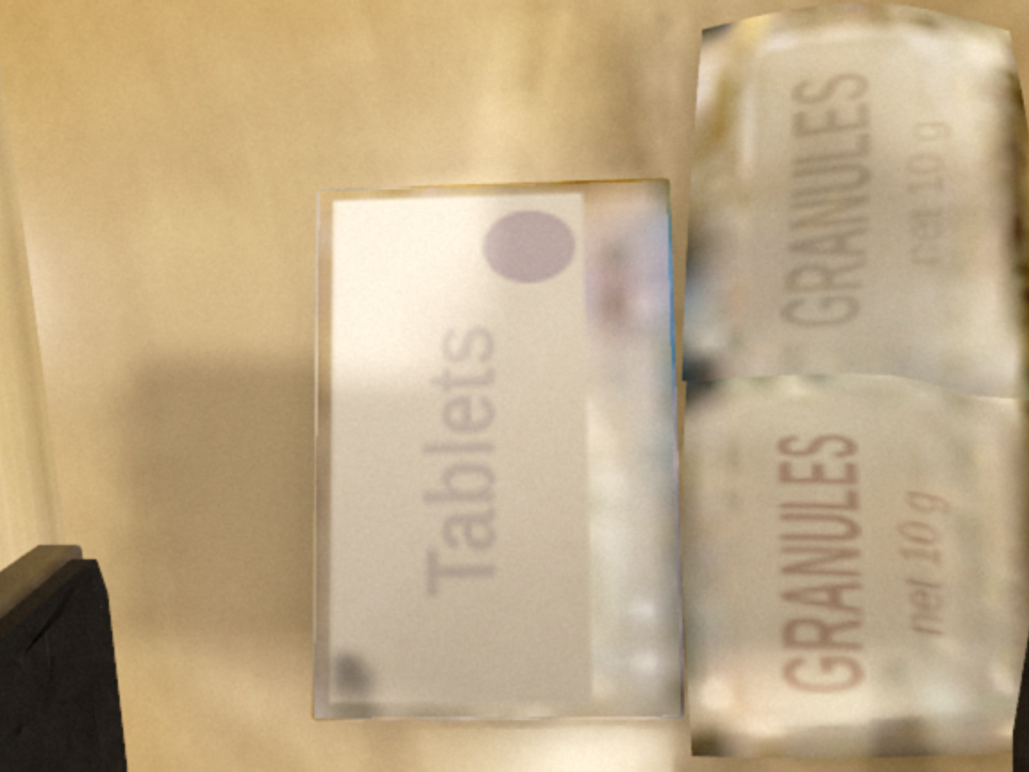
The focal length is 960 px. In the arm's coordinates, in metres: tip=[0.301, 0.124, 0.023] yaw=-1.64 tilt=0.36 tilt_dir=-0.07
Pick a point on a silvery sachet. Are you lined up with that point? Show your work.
Silvery sachet: pixel (824, 542)
Going straight down, the gripper lands at: (575, 584)
Error right in the picture ≈ 0.050 m
Error up in the picture ≈ 0.005 m
Picture right, in the arm's axes = (cos(yaw), sin(yaw)) = (cos(-1.64), sin(-1.64)) = (-0.069, -0.998)
Picture up, in the arm's axes = (-sin(yaw), cos(yaw)) = (0.998, -0.069)
Move = error right × picture right + error up × picture up = 0.050 × (-0.069, -0.998) + 0.005 × (0.998, -0.069) = (0.002, -0.050) m
Target = tip + move = (0.301, 0.124) + (0.002, -0.050) = (0.303, 0.074) m
Length of the move = √(0.002² + (-0.050)²) = 0.050 m
Lined up (within 0.02 m)? 0.050 ≥ 0.02, so no
